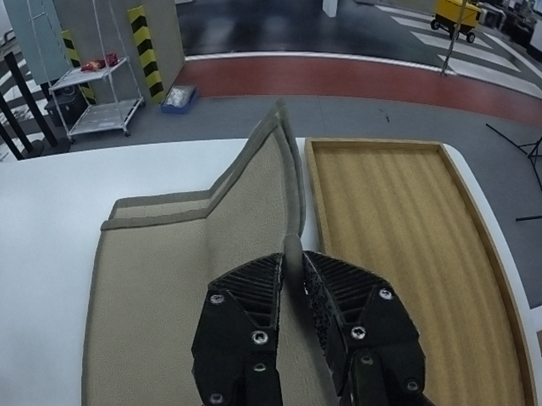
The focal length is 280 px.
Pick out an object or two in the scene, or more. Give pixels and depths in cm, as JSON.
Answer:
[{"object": "blue bin", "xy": [185, 108], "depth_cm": 188.4}, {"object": "wooden tray wall", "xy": [506, 295], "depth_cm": 26.9}, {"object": "rack", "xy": [119, 111], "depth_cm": 162.5}]

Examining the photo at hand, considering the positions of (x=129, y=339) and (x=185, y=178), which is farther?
(x=185, y=178)

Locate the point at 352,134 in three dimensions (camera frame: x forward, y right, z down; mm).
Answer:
(1735, 532, -449)

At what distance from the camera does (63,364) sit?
238mm

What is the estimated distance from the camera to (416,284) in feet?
0.99

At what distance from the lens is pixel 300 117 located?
1.84m

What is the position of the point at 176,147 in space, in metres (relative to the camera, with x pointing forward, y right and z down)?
(0.465, -0.165, -0.097)

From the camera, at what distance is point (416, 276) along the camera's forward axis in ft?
1.01

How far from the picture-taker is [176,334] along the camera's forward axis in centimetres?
26.7

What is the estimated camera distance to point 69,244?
343mm

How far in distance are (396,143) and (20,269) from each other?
0.66 metres

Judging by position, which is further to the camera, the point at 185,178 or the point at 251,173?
the point at 185,178

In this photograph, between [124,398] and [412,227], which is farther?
[412,227]

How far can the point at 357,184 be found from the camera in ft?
1.31

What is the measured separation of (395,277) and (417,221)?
3.90 inches

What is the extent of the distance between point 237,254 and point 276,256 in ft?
0.39

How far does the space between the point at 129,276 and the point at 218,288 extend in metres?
0.27

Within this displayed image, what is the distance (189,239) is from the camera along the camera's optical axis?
0.33 m
